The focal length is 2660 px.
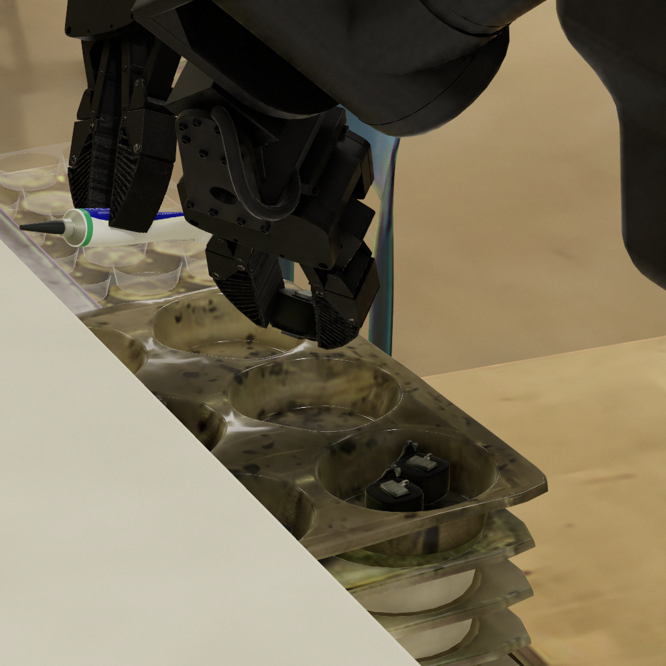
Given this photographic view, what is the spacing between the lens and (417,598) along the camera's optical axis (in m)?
1.513

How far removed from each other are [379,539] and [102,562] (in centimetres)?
81.8

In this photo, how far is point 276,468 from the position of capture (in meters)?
1.533

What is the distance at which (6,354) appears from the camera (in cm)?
77.1

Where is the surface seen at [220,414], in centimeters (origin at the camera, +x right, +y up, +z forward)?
(-6.7, -4.9, 160.2)

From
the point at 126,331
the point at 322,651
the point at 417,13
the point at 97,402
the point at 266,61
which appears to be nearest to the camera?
the point at 322,651

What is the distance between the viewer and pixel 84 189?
1656 millimetres

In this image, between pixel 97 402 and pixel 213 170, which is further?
pixel 213 170

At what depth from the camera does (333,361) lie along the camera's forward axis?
5.505 ft

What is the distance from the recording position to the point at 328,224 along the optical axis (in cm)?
125.8

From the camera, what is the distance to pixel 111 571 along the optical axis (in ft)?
2.135

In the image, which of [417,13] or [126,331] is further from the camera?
[126,331]

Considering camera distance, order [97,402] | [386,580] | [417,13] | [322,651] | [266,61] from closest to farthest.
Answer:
[322,651], [97,402], [417,13], [266,61], [386,580]

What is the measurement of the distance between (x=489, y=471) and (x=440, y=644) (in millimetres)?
105

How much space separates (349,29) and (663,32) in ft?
1.264

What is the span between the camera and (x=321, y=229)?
4.119 ft

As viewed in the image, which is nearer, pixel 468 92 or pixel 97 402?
pixel 97 402

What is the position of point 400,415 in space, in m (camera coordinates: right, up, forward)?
(0.041, -0.049, 1.600)

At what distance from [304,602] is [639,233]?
36.85 inches

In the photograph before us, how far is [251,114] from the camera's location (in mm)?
1163

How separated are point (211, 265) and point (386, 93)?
29.3cm

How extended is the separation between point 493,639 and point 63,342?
31.81 inches

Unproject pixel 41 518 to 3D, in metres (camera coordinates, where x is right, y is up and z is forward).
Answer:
(-0.074, -0.047, 0.676)
